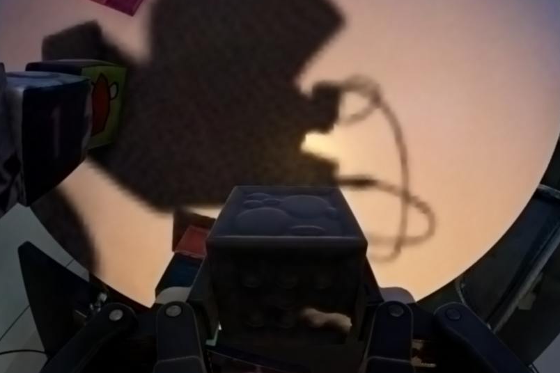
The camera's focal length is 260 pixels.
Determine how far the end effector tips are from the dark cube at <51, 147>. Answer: My estimate: 16.5 centimetres.
